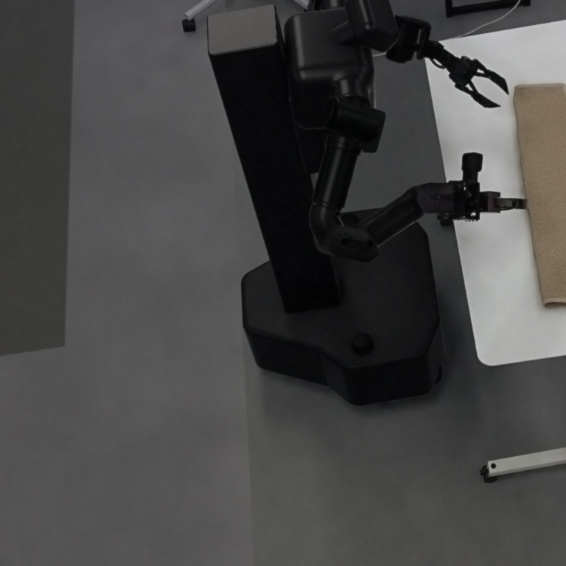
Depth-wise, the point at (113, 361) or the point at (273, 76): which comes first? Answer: the point at (273, 76)
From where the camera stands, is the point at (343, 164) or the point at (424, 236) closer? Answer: the point at (343, 164)
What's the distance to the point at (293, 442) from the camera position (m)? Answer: 4.42 meters
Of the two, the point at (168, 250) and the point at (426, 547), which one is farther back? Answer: the point at (168, 250)
